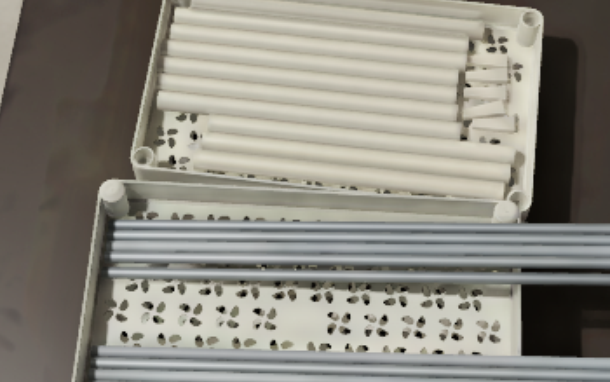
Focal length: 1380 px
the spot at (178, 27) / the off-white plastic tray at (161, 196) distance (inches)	7
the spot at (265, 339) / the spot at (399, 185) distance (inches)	7
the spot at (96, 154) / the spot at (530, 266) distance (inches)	15
